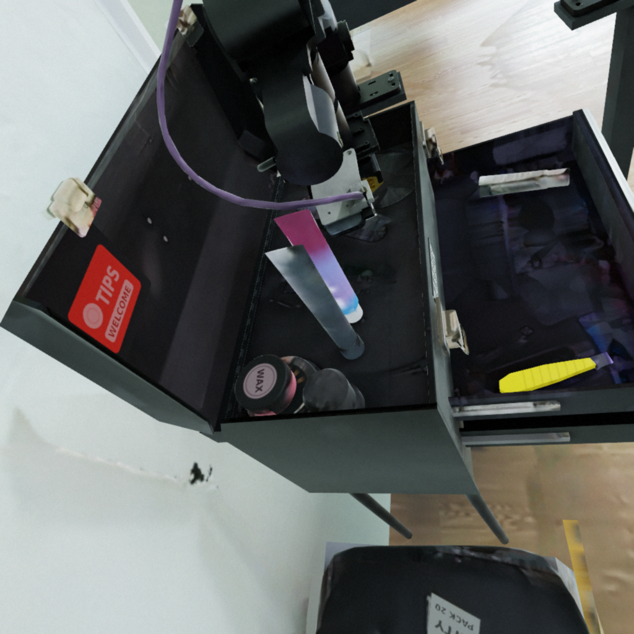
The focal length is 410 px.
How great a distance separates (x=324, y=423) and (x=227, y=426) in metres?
0.10

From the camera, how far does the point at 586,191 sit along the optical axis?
20.40 inches

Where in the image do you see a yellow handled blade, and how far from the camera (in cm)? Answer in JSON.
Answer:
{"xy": [553, 375], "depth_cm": 40.5}

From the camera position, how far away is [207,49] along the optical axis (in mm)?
522

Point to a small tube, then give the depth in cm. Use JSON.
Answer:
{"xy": [532, 182], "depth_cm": 54.0}

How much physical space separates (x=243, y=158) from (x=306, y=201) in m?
0.34

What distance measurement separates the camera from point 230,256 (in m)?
0.54

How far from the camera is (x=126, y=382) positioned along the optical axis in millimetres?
329

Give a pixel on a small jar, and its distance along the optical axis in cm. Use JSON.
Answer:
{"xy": [259, 389], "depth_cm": 40.9}

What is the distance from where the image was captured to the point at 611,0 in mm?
582

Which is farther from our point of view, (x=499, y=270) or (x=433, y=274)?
(x=499, y=270)

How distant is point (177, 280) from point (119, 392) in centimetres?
14.7

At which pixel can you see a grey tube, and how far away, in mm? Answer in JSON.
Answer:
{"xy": [307, 274], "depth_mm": 341}

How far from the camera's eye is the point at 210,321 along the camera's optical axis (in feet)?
1.59

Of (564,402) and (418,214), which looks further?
(418,214)

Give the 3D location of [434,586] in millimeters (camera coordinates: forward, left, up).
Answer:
(545, -158, -360)

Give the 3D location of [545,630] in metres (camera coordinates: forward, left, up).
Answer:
(0.492, -0.276, -0.378)

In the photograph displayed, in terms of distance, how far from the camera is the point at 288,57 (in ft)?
1.08

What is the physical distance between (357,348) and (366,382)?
0.119ft

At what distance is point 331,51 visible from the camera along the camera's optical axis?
2.036ft

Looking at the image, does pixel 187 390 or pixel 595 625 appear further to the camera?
pixel 595 625
